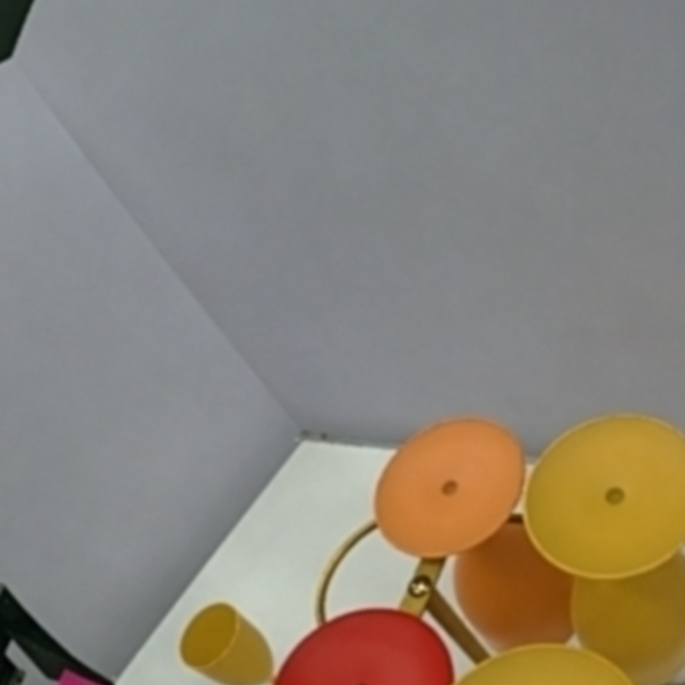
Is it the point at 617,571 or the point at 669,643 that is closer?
the point at 617,571

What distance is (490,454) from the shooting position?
0.735ft

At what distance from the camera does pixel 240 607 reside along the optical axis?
0.697 m

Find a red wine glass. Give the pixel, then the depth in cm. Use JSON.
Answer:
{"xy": [395, 674], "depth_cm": 16.1}

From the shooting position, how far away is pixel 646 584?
7.40 inches

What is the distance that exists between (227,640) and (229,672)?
0.081m

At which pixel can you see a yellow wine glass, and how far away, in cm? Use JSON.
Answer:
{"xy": [643, 587], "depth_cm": 18.8}

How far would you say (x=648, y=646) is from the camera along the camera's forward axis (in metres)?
0.188

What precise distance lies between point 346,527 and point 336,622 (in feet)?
1.861

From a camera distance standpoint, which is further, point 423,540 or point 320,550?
point 320,550

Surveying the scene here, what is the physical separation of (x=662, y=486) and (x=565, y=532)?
0.042 metres

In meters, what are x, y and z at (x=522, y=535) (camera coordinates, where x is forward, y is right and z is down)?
(0.254, 0.099, 0.103)

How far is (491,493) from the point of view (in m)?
0.208

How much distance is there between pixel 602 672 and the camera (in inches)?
4.74

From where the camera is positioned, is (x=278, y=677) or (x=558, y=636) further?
(x=558, y=636)

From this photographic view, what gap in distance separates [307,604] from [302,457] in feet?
1.136

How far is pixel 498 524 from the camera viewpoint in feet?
0.631

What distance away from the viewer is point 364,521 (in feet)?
2.383

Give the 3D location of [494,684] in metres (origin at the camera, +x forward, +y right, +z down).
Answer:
(0.136, 0.051, 0.110)
